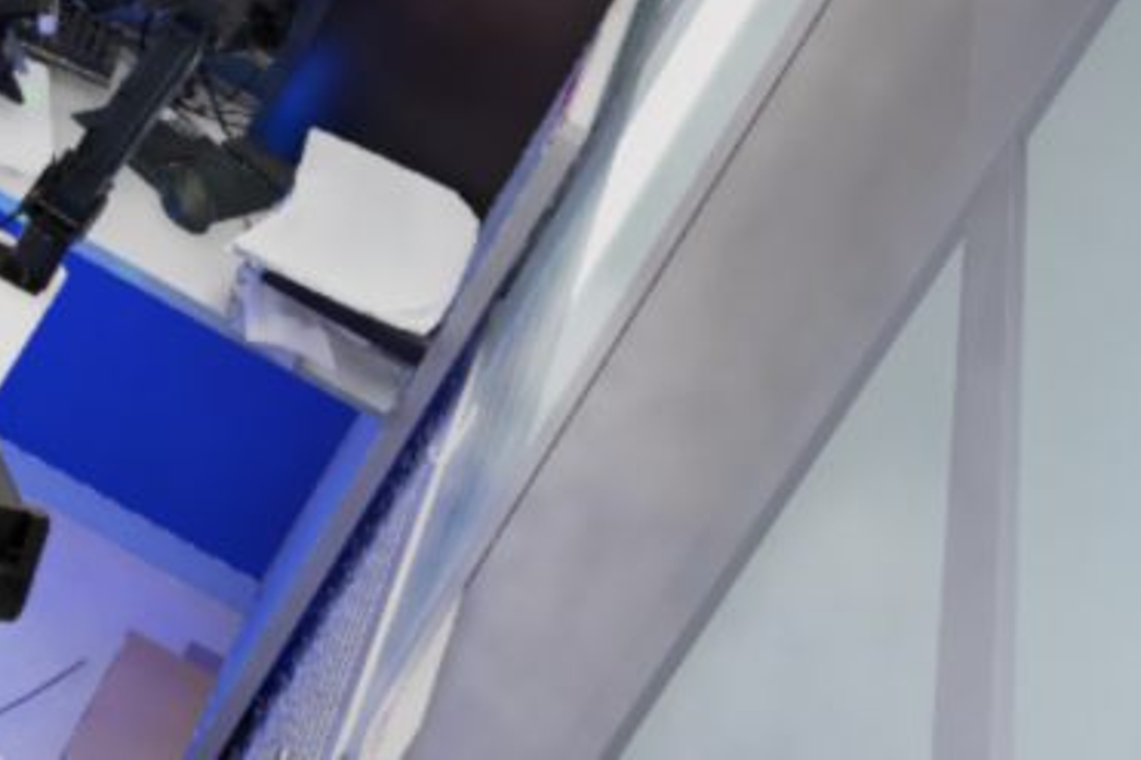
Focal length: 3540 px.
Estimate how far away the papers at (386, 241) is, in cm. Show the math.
Actual span ≈ 23.5 cm
Edge pixels: (292, 198), (460, 276)
Span in pixels = √((460 − 292)² + (276 − 198)²) = 185 px
Distance from the camera = focal length × actual span / span in pixels = 3540 × 23.5 / 185 = 449.7 cm
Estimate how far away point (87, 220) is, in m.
4.17
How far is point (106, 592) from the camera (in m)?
5.14
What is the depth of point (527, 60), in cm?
460.2
